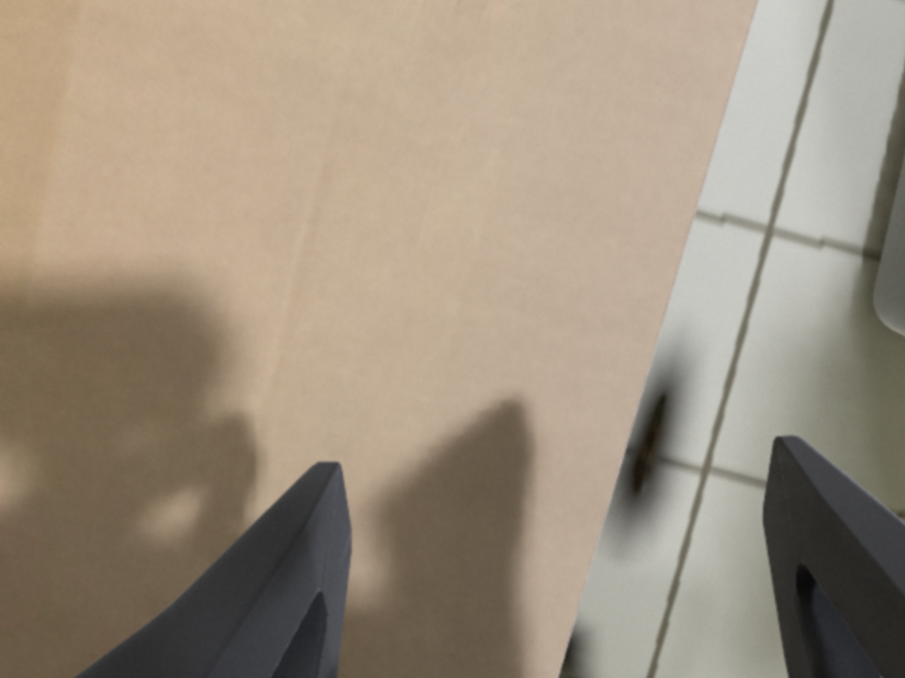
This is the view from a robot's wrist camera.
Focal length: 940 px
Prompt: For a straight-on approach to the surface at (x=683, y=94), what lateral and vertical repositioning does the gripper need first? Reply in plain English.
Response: It needs 2.8 cm right and 1.3 cm up.

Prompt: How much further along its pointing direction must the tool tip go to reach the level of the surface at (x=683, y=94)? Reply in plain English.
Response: Something like 9.7 cm.

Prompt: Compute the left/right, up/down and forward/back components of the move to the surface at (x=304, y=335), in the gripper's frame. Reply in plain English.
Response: Move the gripper 5.1 cm left, 3.2 cm down and 7.6 cm forward.

